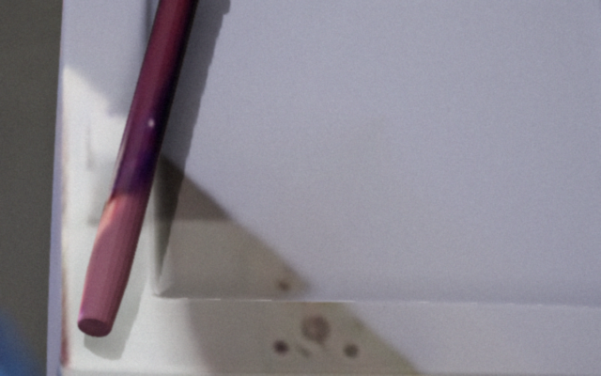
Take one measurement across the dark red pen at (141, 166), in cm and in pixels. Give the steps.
Physical size ≈ 1.0 cm
Endpoints: (116, 160), (156, 171)
Apparent size = √((156 − 116)² + (171 − 160)²) = 41 px
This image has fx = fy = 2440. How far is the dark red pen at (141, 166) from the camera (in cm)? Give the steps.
Distance = focal length × physical size ÷ apparent size = 2440 × 1.0 ÷ 41 = 59.5 cm
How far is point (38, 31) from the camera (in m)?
0.76
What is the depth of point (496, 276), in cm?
61.1
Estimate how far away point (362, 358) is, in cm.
58.5
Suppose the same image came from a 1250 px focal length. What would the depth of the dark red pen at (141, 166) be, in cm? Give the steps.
Distance = focal length × physical size ÷ apparent size = 1250 × 1.0 ÷ 41 = 30.5 cm
